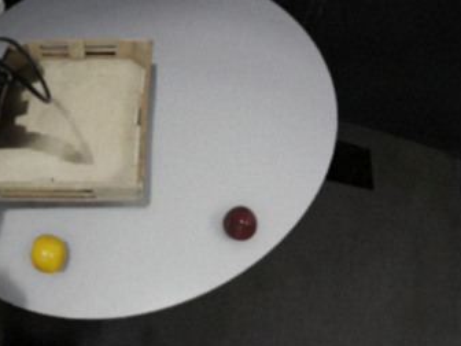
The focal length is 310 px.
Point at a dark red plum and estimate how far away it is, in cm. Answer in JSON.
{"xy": [243, 220], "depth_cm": 46.1}
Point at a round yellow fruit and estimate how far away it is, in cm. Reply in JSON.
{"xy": [45, 249], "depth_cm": 40.2}
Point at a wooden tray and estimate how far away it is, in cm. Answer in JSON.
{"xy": [95, 103], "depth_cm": 47.5}
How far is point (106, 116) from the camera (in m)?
0.473
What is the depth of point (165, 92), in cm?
57.6
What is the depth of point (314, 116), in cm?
60.8
